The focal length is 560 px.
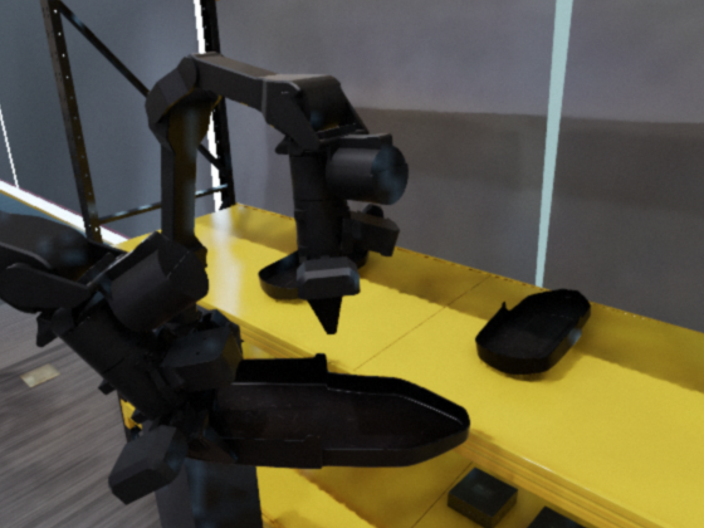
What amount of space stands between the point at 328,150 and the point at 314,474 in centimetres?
114.0

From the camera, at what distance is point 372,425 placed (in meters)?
0.635

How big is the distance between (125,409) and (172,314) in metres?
1.487

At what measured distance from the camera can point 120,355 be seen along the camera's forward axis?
47.2 centimetres

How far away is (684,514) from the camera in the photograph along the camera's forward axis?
0.701m

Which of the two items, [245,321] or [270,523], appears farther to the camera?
[270,523]

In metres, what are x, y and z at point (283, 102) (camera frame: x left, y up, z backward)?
(0.068, 0.161, -0.548)

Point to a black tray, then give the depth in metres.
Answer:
[541,327], 1.085 metres

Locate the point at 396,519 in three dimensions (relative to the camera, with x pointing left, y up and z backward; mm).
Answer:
(-101, -592, -1353)

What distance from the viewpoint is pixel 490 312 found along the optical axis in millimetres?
1156

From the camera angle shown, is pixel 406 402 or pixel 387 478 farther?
pixel 387 478

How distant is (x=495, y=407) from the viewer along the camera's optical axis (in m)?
0.885

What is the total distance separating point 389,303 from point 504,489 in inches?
21.78

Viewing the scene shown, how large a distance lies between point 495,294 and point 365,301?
28.0 centimetres

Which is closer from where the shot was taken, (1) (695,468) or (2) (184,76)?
(2) (184,76)

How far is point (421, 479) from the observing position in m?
1.463

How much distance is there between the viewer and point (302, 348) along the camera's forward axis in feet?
3.435

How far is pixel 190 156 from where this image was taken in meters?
0.775

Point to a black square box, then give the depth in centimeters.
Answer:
(484, 504), 133.6 centimeters
